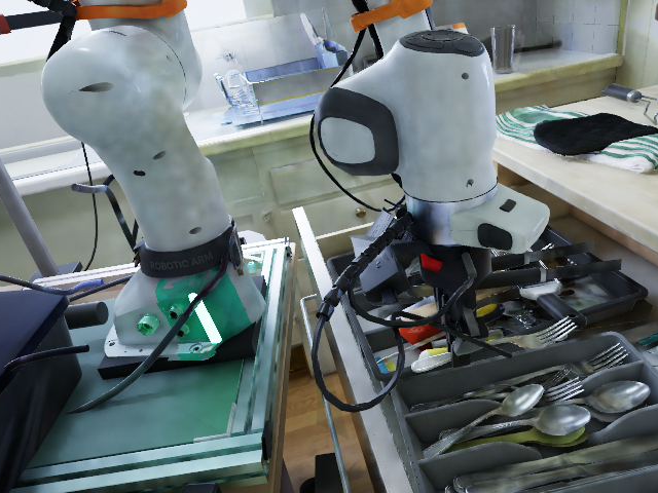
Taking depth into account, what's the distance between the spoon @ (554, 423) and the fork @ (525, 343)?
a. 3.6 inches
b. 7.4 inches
a.
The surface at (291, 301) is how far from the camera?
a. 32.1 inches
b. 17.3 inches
a.
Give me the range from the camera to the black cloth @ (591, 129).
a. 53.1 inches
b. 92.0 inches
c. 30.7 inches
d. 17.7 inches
c.
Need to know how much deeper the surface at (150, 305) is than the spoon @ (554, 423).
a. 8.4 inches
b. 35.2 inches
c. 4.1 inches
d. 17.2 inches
c.
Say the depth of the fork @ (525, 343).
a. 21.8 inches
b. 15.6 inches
a.
